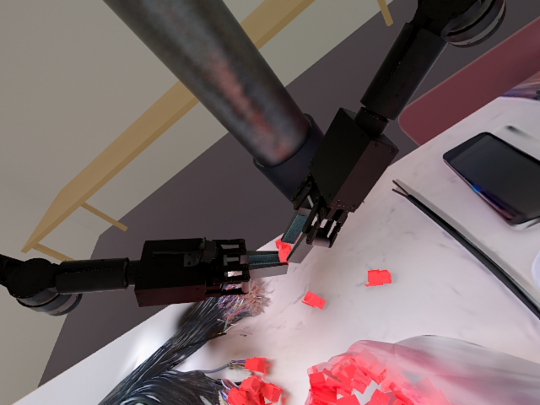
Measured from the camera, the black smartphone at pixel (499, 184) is 392mm away.
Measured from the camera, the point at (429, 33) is 272mm away.
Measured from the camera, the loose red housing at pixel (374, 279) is 417mm away.
